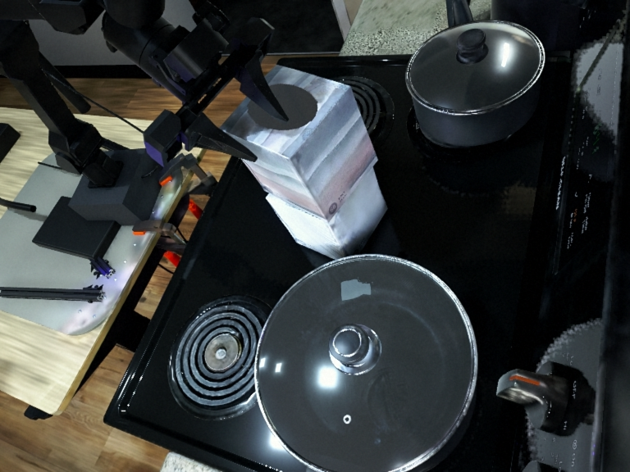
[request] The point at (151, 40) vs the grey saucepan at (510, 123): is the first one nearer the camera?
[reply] yes
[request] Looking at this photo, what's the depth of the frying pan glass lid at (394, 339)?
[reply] 0.550 meters
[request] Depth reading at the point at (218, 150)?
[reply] 0.538 meters
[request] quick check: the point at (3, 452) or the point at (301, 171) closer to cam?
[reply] the point at (301, 171)
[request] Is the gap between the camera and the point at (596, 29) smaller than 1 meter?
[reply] yes
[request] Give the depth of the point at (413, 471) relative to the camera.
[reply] 0.561 meters
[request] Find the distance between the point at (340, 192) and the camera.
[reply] 0.604 meters
